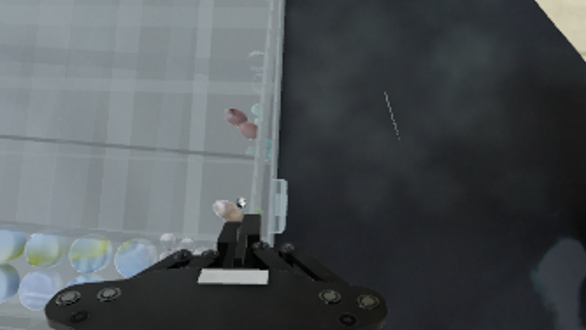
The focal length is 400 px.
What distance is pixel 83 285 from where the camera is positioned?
11.3 centimetres

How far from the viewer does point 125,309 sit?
0.10 meters

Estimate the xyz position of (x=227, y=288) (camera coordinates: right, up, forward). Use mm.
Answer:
(-20, -34, 114)

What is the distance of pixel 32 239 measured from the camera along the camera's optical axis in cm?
23.0

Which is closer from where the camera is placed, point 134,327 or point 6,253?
point 134,327

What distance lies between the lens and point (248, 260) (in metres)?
0.14

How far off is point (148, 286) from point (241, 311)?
0.03m

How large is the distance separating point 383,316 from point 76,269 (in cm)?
19.5

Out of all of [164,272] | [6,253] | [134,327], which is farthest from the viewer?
[6,253]

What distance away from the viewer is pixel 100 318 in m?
0.10

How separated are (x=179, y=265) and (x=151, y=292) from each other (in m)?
0.03

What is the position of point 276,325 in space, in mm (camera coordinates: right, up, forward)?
(-5, -39, 100)

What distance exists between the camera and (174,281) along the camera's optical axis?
0.381ft

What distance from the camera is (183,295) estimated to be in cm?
11.0

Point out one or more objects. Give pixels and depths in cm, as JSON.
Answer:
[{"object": "large clear compartment case", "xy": [274, 186], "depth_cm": 24.1}]

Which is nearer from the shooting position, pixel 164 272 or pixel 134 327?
pixel 134 327

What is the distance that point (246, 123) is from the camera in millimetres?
231
